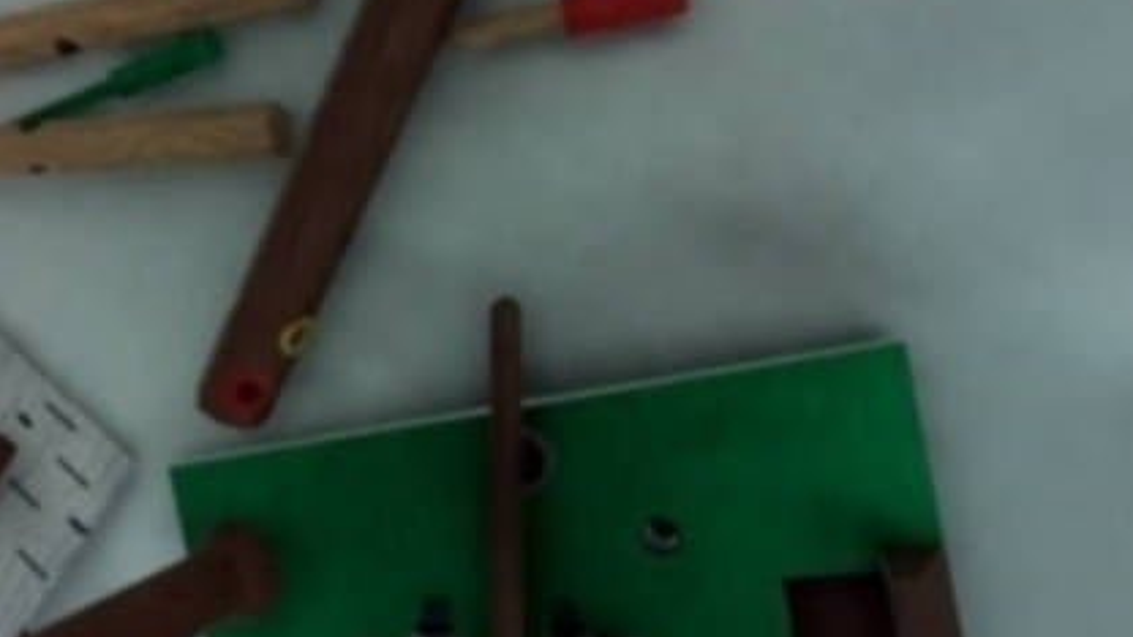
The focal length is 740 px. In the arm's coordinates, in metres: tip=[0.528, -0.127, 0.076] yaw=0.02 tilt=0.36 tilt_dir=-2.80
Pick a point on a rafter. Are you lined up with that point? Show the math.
Rafter: pixel (80, 20)
Spot straight below the gripper: (537, 579)
Error right in the image ≈ -0.163 m
Error up in the image ≈ 0.174 m
Image right, in the arm's axes = (cos(yaw), sin(yaw)) = (cos(0.02), sin(0.02)) = (1.000, 0.020)
Image up, in the arm's axes = (-sin(yaw), cos(yaw)) = (-0.020, 1.000)
Move = error right · image right + error up · image up = -0.163 · (1.000, 0.020) + 0.174 · (-0.020, 1.000) = (-0.166, 0.171) m
Target = tip + move = (0.528, -0.127) + (-0.166, 0.171) = (0.362, 0.044) m
Distance to move = √((-0.166)² + 0.171²) = 0.238 m
Lined up (within 0.02 m)? 0.238 ≥ 0.02, so no
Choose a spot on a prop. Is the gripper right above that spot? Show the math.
Prop: pixel (507, 494)
Spot straight below the gripper: (537, 579)
Error right in the image ≈ -0.005 m
Error up in the image ≈ 0.028 m
Image right, in the arm's axes = (cos(yaw), sin(yaw)) = (cos(0.02), sin(0.02)) = (1.000, 0.020)
Image up, in the arm's axes = (-sin(yaw), cos(yaw)) = (-0.020, 1.000)
Move = error right · image right + error up · image up = -0.005 · (1.000, 0.020) + 0.028 · (-0.020, 1.000) = (-0.006, 0.028) m
Target = tip + move = (0.528, -0.127) + (-0.006, 0.028) = (0.522, -0.099) m
Distance to move = √((-0.006)² + 0.028²) = 0.029 m
Lined up (within 0.02 m)? 0.029 ≥ 0.02, so no
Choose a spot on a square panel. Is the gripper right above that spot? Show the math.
Square panel: pixel (4, 436)
Spot straight below the gripper: (537, 579)
Error right in the image ≈ -0.215 m
Error up in the image ≈ 0.025 m
Image right, in the arm's axes = (cos(yaw), sin(yaw)) = (cos(0.02), sin(0.02)) = (1.000, 0.020)
Image up, in the arm's axes = (-sin(yaw), cos(yaw)) = (-0.020, 1.000)
Move = error right · image right + error up · image up = -0.215 · (1.000, 0.020) + 0.025 · (-0.020, 1.000) = (-0.215, 0.021) m
Target = tip + move = (0.528, -0.127) + (-0.215, 0.021) = (0.313, -0.106) m
Distance to move = √((-0.215)² + 0.021²) = 0.216 m
Lined up (within 0.02 m)? 0.216 ≥ 0.02, so no
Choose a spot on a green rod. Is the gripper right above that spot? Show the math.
Green rod: pixel (129, 80)
Spot straight below the gripper: (537, 579)
Error right in the image ≈ -0.146 m
Error up in the image ≈ 0.154 m
Image right, in the arm's axes = (cos(yaw), sin(yaw)) = (cos(0.02), sin(0.02)) = (1.000, 0.020)
Image up, in the arm's axes = (-sin(yaw), cos(yaw)) = (-0.020, 1.000)
Move = error right · image right + error up · image up = -0.146 · (1.000, 0.020) + 0.154 · (-0.020, 1.000) = (-0.149, 0.151) m
Target = tip + move = (0.528, -0.127) + (-0.149, 0.151) = (0.379, 0.024) m
Distance to move = √((-0.149)² + 0.151²) = 0.212 m
Lined up (within 0.02 m)? 0.212 ≥ 0.02, so no
